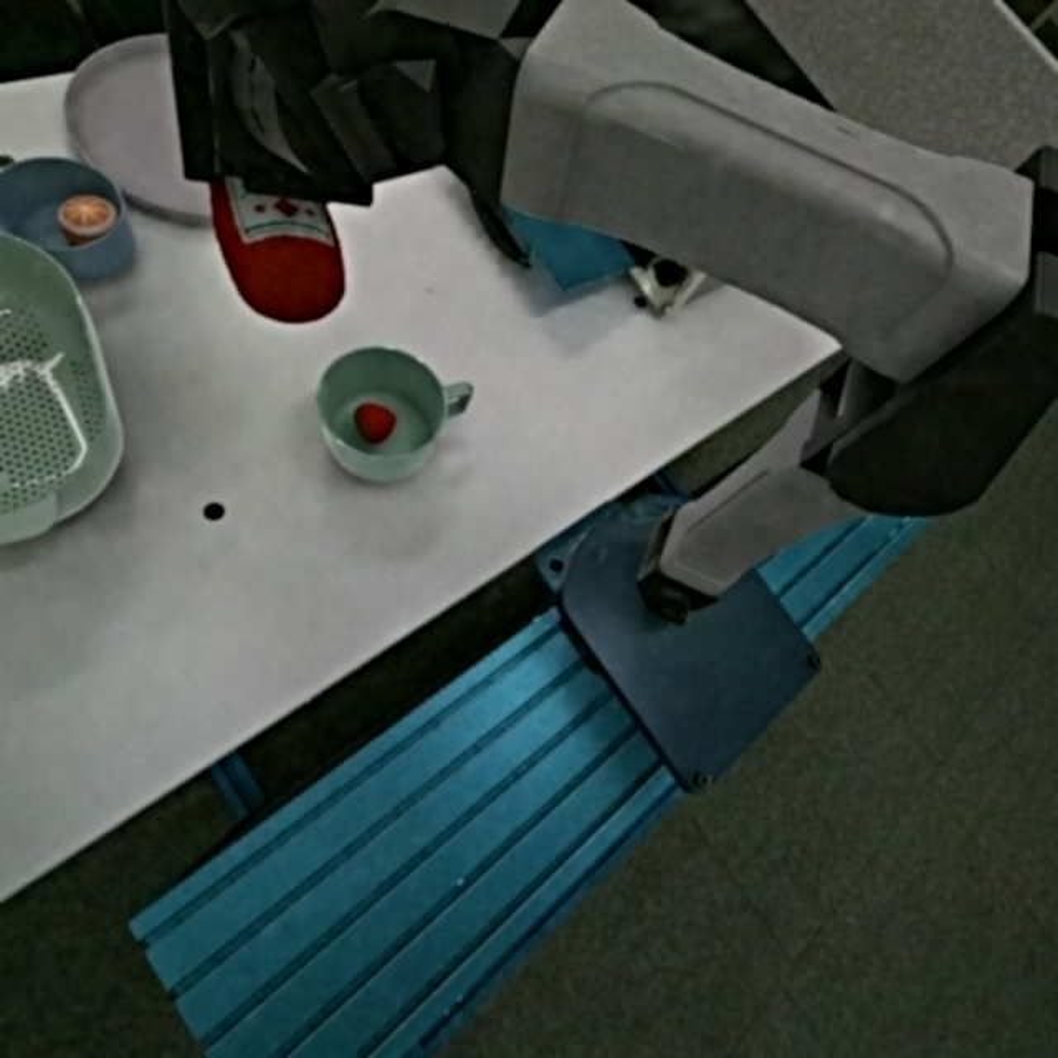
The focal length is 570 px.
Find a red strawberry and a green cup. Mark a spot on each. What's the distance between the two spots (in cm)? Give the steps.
Red strawberry: at (372, 425), depth ≈ 59.2 cm
Green cup: at (397, 458), depth ≈ 54.9 cm
Gap across the image ≈ 5.3 cm
Depth gap = 59.2 − 54.9 = 4.3 cm
Distance = √(gap across the image² + depth gap²) = √(5.3² + 4.3²) = 6.8 cm
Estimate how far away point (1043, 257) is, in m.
0.185
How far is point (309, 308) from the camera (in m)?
0.377
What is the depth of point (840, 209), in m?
0.192
